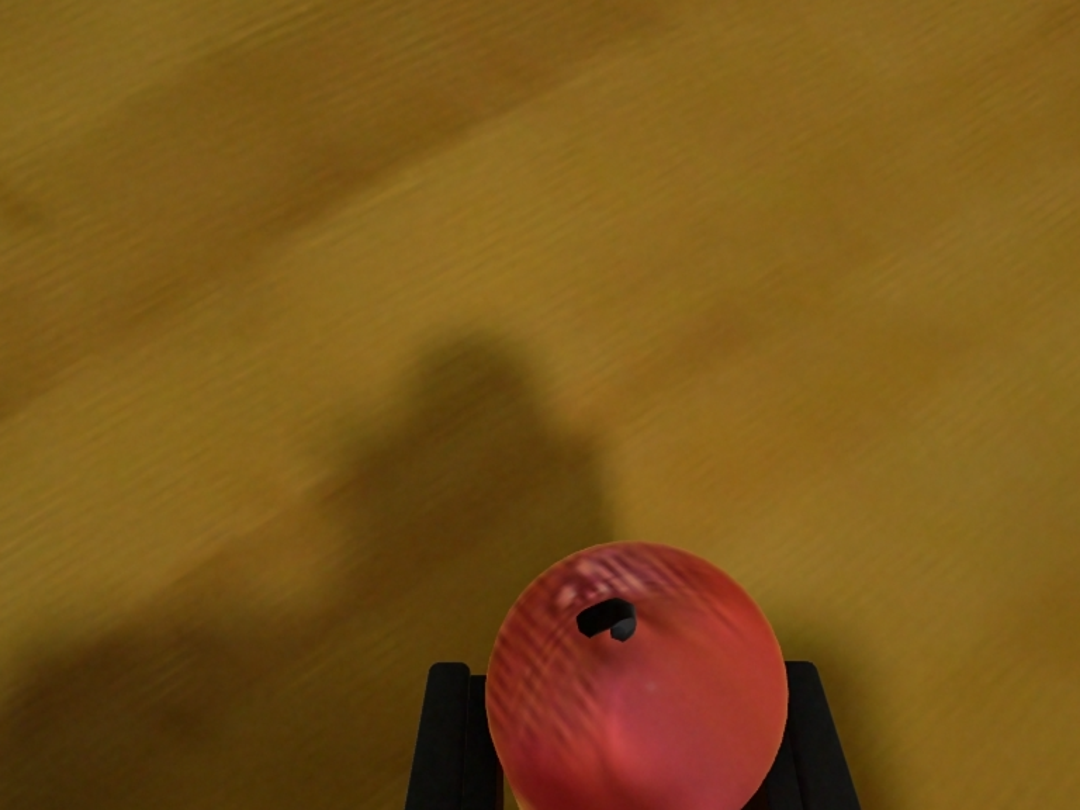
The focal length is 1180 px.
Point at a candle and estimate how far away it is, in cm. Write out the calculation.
Pixel: (619, 695)
Edge pixels: (486, 675), (786, 675)
Size in pixels = 786 - 486 = 300 px
Actual size ≈ 2.5 cm
Distance = focal length · actual size / size in pixels = 1180 · 2.5 / 300 = 9.8 cm
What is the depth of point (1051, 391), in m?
0.226
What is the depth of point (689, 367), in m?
0.228
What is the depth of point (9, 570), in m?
0.213
